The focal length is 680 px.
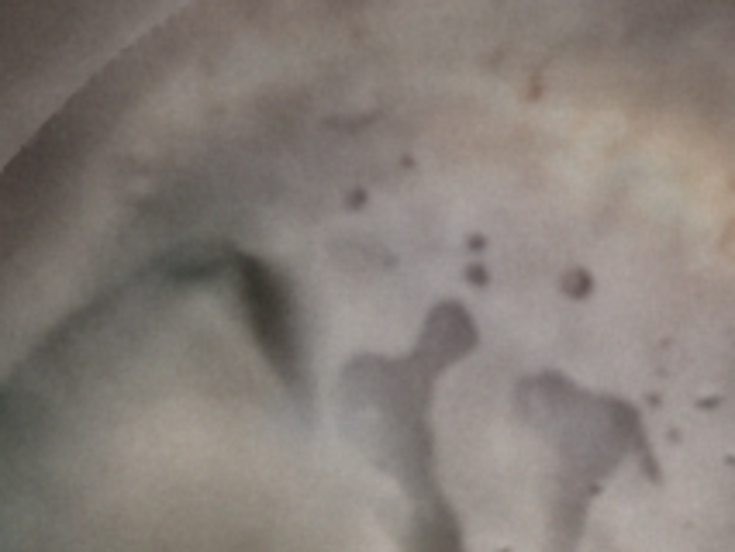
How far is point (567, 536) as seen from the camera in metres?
0.158

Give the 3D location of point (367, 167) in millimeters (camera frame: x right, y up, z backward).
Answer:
(-2, 22, -144)

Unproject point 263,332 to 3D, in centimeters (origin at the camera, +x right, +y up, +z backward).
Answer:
(-2.3, -1.2, -14.0)

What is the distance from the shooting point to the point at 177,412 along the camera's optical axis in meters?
0.135

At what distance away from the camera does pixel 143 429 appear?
133 millimetres

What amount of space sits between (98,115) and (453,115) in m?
0.071

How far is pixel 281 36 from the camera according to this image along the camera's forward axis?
0.123 meters

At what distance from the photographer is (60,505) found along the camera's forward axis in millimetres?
128

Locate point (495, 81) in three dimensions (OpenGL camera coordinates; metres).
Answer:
(0.022, 0.037, -0.145)

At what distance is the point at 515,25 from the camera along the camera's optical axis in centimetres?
13.9

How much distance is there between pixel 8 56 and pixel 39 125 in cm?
1.7

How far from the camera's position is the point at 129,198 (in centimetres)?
12.2

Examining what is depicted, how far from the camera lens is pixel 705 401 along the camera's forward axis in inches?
6.44

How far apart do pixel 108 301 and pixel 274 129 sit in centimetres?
4.7

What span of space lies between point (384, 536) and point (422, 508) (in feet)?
0.033

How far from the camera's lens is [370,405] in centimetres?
14.7
